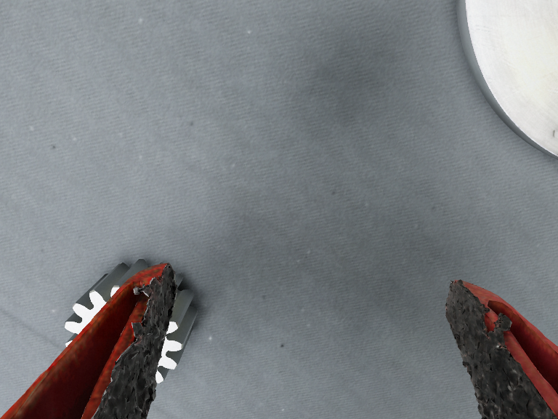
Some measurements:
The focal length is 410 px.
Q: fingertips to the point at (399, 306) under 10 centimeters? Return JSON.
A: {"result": true}
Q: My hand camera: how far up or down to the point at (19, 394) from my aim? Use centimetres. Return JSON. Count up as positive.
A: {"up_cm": -9.0}
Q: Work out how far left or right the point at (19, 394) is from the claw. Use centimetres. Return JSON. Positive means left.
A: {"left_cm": 12.5}
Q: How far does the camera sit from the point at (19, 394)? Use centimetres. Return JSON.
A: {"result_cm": 18.2}
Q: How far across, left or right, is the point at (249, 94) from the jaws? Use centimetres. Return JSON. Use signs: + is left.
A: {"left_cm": 2.1}
